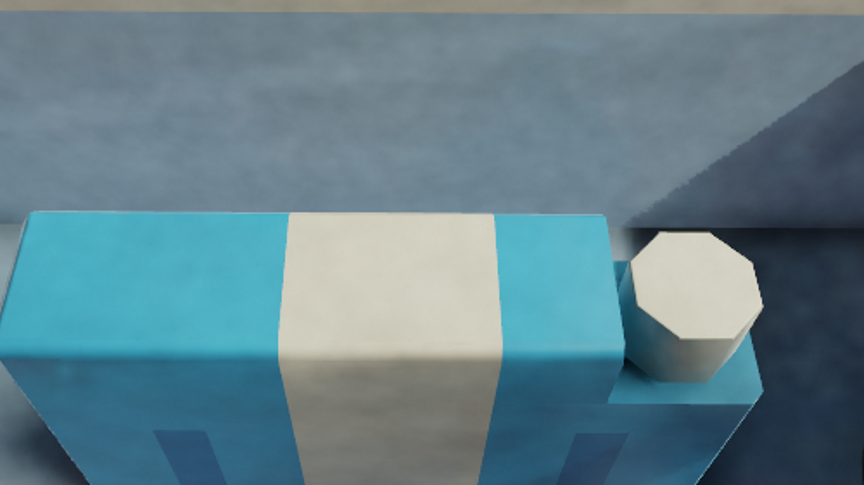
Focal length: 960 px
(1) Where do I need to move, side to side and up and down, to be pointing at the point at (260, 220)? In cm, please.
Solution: 1.1 left, then 1.4 up
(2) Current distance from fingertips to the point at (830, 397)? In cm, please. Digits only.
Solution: 8.4
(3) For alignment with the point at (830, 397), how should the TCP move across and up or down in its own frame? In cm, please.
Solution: 6.7 right, then 2.2 down
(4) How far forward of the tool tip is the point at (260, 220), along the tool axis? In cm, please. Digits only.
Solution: 1.7
